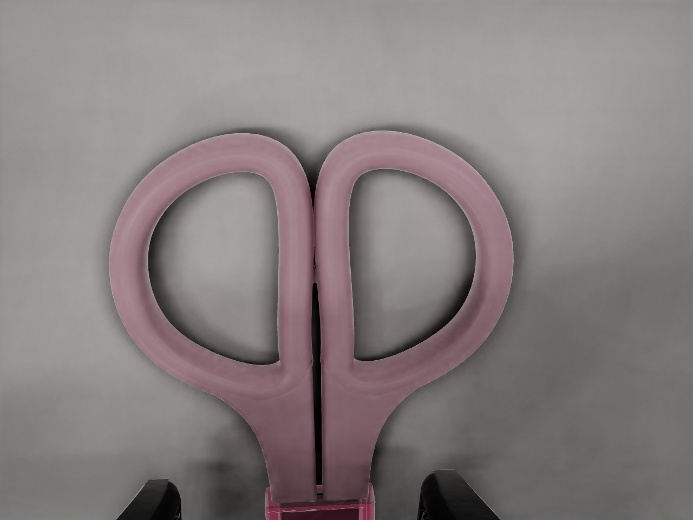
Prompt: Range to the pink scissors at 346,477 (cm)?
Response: 11.5 centimetres

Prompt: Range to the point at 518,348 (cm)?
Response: 11.8 centimetres

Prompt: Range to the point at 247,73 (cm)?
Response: 10.3 centimetres

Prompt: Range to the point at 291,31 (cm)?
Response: 10.1 centimetres

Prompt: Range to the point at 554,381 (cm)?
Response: 12.1 centimetres

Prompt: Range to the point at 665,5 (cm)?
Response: 10.3 centimetres

